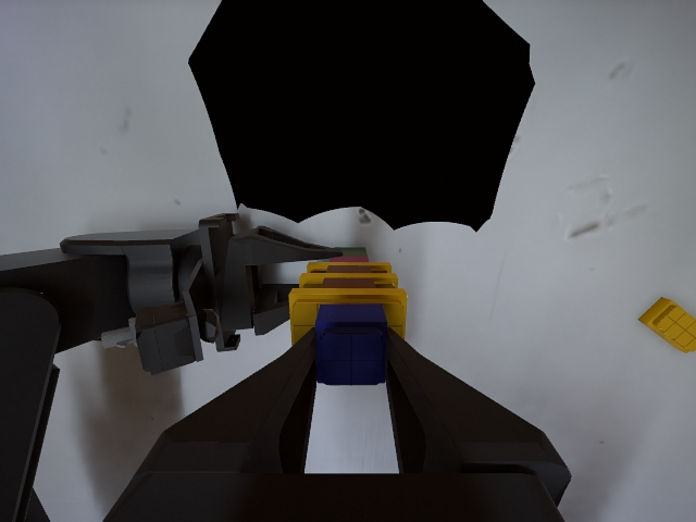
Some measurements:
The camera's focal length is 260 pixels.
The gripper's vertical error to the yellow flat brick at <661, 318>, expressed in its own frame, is 76 mm down.
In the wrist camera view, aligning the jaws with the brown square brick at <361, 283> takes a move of 6 mm right and 8 mm up.
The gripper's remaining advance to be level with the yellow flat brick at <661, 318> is 121 mm.
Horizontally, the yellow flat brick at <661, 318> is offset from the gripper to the right.
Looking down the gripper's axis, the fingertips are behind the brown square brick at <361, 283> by 39 mm.
